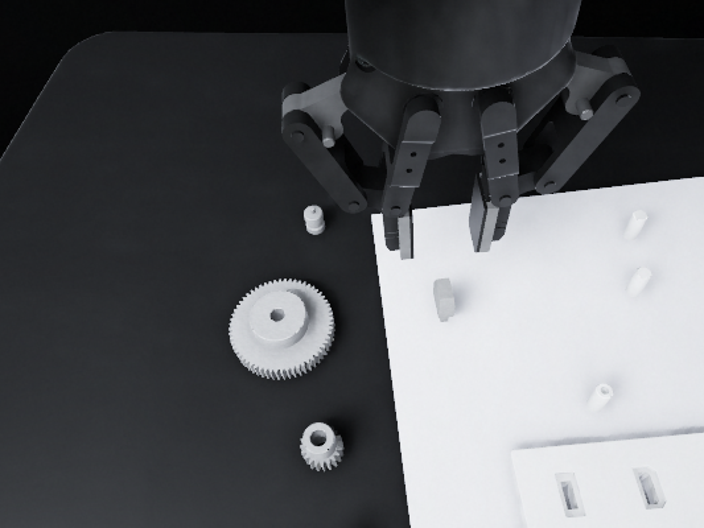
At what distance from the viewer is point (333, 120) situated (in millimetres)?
233

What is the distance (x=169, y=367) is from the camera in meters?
0.351

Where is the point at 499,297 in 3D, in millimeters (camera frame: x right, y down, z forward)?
(86, 20, 354)

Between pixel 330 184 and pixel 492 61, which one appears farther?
pixel 330 184

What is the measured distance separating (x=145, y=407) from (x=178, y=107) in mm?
251

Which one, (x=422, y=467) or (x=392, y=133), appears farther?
(x=422, y=467)

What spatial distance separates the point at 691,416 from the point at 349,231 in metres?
0.217

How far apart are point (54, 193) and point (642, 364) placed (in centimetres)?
40.5

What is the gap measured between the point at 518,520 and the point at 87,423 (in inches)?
9.30

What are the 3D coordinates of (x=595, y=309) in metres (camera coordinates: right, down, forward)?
(0.137, 0.026, 0.346)

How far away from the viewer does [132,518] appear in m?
0.306

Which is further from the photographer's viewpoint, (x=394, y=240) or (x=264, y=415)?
(x=264, y=415)

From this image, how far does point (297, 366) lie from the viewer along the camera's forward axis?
1.099 feet

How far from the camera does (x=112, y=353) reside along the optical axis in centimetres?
35.9

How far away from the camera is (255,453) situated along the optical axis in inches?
12.59

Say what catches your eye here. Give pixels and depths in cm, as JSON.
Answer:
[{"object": "large grey gear", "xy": [305, 328], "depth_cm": 34.4}, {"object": "small toothed ring", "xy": [313, 432], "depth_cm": 30.3}]

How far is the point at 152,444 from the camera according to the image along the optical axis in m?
0.326

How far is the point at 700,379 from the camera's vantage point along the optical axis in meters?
0.319
